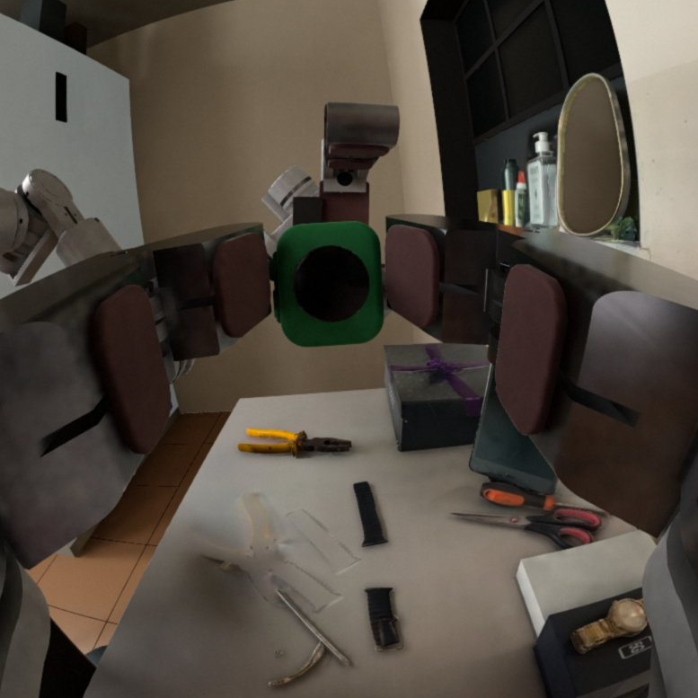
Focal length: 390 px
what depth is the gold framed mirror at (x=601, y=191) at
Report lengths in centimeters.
47.2 cm

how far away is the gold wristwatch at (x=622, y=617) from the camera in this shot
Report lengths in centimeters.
22.6 cm

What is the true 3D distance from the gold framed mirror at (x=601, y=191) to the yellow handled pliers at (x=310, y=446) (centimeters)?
62.4 cm

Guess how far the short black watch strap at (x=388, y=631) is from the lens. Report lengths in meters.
0.325 m

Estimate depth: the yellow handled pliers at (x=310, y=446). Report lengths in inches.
26.0 in

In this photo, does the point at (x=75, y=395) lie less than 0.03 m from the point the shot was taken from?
no

